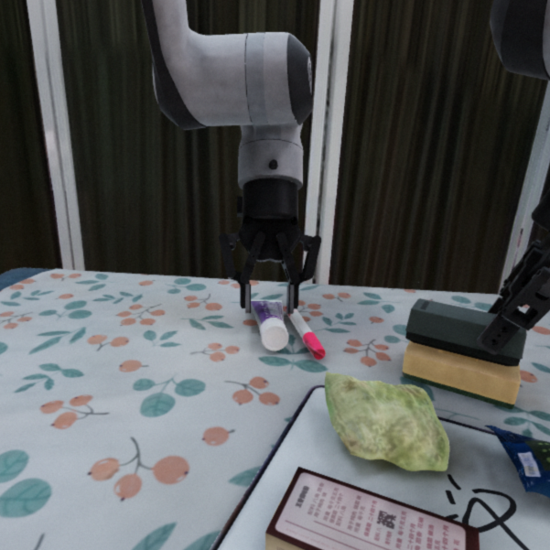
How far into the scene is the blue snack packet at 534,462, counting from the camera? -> 29.2 centimeters, roughly.
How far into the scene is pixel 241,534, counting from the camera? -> 25.8 centimeters, roughly.
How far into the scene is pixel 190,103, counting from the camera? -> 44.7 centimeters, roughly.
